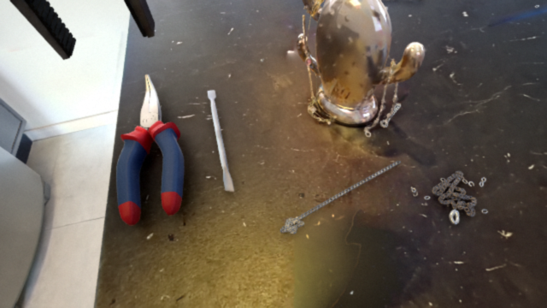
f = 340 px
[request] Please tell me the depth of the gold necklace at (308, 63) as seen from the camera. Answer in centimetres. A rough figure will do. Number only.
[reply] 28
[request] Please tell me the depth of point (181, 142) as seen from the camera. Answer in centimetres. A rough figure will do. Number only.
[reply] 32
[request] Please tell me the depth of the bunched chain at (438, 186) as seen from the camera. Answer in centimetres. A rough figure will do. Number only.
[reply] 25
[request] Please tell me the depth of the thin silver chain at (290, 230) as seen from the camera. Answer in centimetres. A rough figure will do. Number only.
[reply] 25
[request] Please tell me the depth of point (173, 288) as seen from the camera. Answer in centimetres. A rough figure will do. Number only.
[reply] 24
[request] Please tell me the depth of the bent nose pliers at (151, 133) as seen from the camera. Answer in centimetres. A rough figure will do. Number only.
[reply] 30
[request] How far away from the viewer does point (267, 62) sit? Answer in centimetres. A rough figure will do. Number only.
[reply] 37
